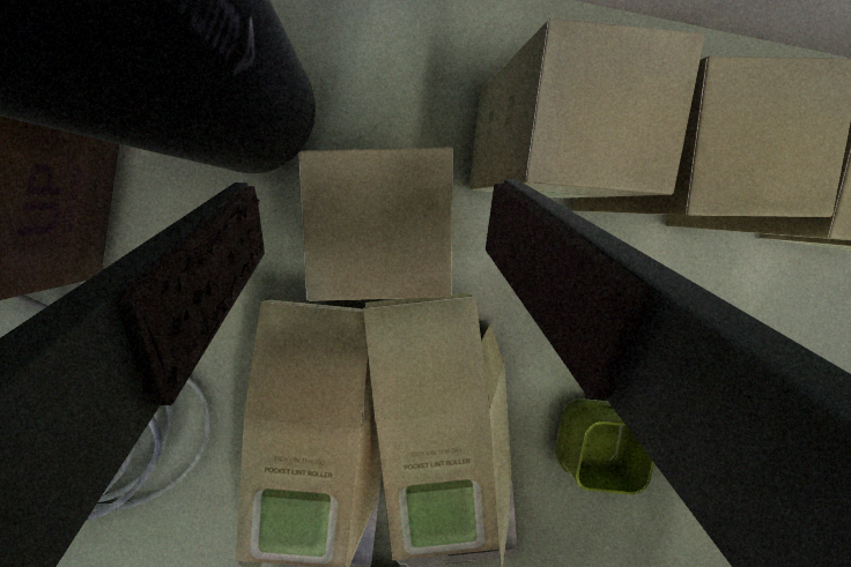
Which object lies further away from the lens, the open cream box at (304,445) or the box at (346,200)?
The open cream box.
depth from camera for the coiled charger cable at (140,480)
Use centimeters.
18.8 centimeters.
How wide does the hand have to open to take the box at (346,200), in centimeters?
4.8 centimeters.
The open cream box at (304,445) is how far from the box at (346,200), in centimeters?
10.6 centimeters.
